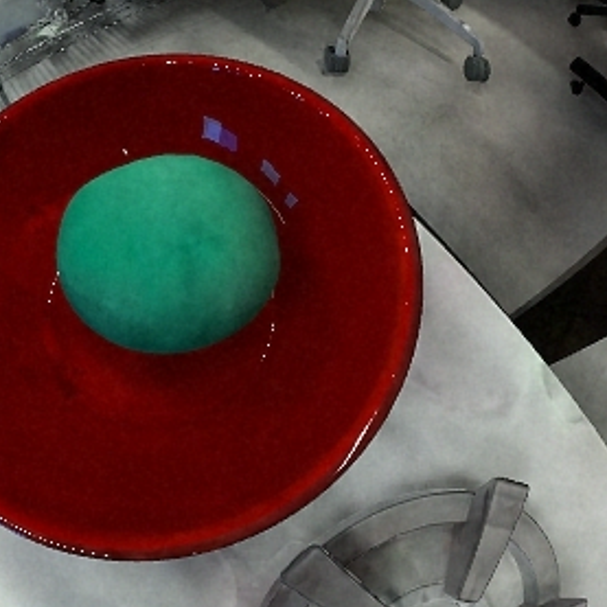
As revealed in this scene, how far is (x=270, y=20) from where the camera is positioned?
931mm

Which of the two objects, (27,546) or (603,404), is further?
(603,404)

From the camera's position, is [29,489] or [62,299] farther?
[62,299]

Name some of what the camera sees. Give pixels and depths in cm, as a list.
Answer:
- green ball (182,292): 9.8 cm

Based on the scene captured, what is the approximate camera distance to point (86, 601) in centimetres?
12.5

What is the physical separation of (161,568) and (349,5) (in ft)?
4.24

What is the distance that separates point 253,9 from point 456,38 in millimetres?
591

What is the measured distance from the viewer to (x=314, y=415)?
11.1 centimetres

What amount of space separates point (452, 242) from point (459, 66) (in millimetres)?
545

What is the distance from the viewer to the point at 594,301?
378 mm

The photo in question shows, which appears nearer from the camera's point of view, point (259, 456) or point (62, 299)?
point (259, 456)

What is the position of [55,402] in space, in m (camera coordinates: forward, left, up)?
(0.122, 0.080, -0.037)

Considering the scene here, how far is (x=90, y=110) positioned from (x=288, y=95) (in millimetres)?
76

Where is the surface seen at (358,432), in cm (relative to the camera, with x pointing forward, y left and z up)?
(8.9, -1.3, -2.8)

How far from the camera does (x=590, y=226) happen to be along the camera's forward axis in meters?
0.78

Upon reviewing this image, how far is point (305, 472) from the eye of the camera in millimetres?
87

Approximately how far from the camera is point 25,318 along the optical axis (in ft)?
0.43

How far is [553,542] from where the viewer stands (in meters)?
0.15
